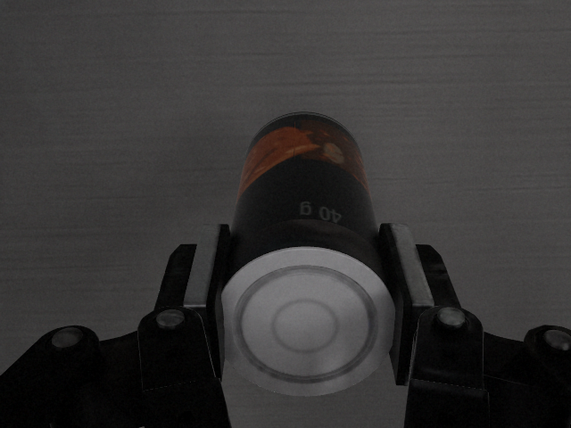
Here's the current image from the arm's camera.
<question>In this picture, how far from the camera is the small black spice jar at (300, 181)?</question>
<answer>Around 16.7 cm.</answer>
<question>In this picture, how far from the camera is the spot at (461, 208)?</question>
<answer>Around 29.9 cm.</answer>
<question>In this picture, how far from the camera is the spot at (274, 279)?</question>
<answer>Around 14.1 cm.</answer>
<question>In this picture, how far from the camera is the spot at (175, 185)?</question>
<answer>Around 29.3 cm.</answer>
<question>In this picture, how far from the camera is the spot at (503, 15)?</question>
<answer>Around 25.7 cm.</answer>
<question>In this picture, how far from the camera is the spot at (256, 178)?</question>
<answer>Around 18.0 cm.</answer>
